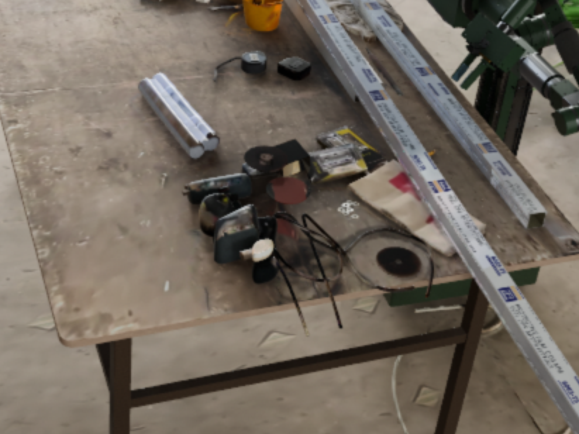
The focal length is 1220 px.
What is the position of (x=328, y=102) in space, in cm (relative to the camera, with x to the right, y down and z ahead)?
(10.5, -30.5, 324.8)

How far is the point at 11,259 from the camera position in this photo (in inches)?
153.02

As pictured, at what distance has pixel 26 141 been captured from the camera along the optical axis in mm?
2973

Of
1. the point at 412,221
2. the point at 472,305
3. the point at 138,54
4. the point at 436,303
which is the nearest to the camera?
the point at 412,221

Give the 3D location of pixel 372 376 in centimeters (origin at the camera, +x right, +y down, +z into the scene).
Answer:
(24.4, 47.1, 363.9)

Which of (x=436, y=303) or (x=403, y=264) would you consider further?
(x=436, y=303)

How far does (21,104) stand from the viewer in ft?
10.164

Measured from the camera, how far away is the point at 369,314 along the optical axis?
12.622ft

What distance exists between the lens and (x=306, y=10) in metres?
3.452

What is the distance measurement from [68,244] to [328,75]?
1004 millimetres

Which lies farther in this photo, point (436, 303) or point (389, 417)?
point (436, 303)

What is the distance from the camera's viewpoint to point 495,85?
3711 millimetres

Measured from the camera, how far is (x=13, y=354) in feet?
11.706

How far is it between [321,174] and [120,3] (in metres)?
0.980

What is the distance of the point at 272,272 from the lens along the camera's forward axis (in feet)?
8.625

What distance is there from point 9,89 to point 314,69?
83.2cm

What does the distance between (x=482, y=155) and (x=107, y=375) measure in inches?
41.51
